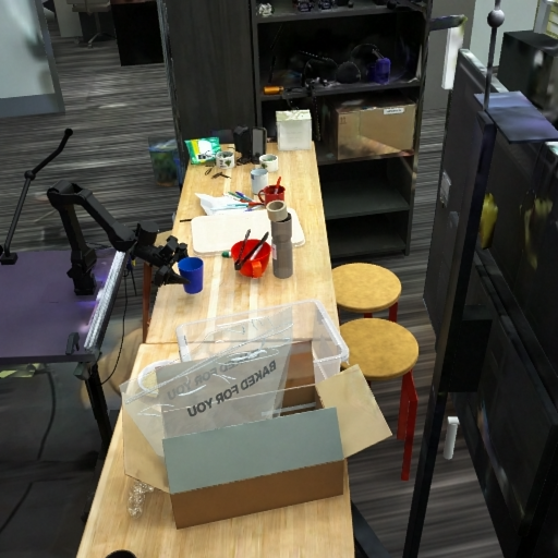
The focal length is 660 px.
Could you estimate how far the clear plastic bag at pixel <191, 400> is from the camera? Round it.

1.4 meters

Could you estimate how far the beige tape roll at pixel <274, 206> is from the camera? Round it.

2.1 meters

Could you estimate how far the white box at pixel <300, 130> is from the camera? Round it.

3.1 meters

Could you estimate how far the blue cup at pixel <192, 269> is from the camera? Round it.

2.1 meters

